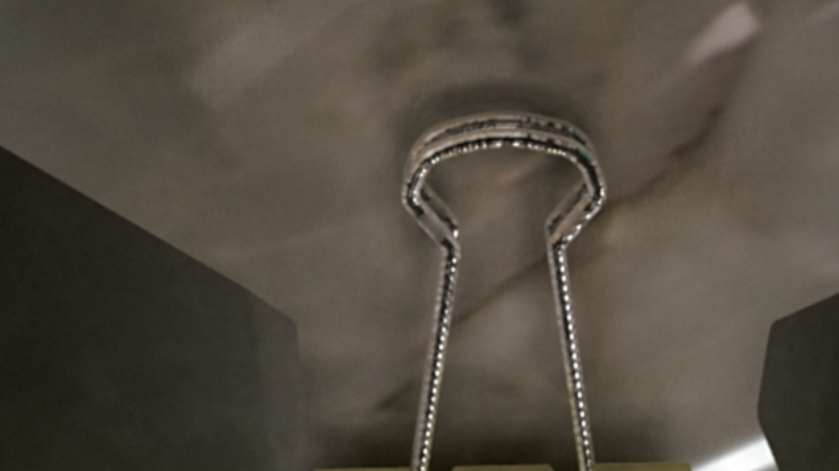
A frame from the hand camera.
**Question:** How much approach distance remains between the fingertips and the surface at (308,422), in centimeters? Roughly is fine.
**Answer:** Estimated 2 centimeters.

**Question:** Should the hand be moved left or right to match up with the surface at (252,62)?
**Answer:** I'm going with left.

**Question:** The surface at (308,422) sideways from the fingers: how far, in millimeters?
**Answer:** It comes to 28 millimeters to the left.

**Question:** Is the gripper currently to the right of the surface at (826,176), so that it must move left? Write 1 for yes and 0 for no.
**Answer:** 0

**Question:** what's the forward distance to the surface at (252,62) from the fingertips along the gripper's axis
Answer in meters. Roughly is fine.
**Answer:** 0.01 meters.

